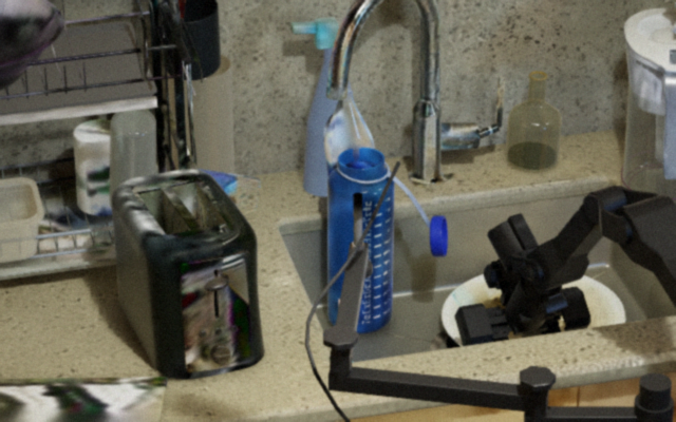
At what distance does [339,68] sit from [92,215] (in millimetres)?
426

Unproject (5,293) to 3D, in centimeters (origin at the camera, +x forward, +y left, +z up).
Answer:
(315.4, 46.2, -11.5)

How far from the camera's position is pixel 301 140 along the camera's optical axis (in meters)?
3.427

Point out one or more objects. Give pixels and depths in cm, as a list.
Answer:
- glass bottle (525, 153): 341.7 cm
- black toaster (187, 282): 288.1 cm
- wire dish rack (115, 78): 310.8 cm

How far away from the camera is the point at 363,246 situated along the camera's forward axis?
2424mm

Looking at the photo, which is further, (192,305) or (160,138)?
(160,138)

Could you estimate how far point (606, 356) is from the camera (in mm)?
2999

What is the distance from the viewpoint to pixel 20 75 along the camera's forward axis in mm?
3039

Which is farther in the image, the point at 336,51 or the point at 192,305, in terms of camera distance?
the point at 336,51

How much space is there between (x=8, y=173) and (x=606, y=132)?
93.0 cm

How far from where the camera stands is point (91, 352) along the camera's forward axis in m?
3.022

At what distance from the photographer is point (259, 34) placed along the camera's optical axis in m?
3.322

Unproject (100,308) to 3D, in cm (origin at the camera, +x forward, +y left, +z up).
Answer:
(311.7, 32.6, -13.4)

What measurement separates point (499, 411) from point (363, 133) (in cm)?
49.6

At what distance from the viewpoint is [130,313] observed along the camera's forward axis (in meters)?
3.068

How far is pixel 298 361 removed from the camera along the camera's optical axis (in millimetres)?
2998

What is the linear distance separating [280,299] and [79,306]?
0.277m

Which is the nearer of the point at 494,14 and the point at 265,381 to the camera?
the point at 265,381
